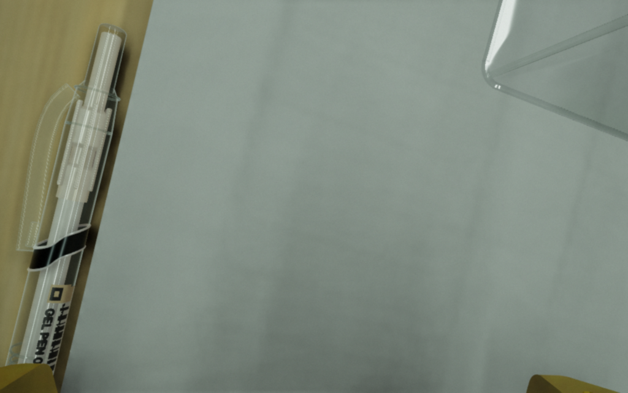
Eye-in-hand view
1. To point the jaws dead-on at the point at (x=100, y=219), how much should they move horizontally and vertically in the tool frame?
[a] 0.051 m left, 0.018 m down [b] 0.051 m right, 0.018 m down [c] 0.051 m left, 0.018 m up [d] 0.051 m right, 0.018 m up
[c] 0.051 m left, 0.018 m up
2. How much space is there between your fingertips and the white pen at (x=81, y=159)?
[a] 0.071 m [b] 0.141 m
[a] 0.071 m
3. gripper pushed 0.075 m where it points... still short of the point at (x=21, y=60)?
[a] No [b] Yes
[a] No
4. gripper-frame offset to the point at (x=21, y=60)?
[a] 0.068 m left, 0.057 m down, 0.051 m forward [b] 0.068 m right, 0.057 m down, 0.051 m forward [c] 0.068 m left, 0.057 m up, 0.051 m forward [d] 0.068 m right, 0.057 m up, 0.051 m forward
[c] 0.068 m left, 0.057 m up, 0.051 m forward
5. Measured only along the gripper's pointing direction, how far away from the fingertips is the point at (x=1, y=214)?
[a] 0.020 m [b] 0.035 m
[b] 0.035 m
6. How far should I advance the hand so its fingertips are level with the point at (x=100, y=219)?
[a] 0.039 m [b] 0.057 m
[a] 0.039 m
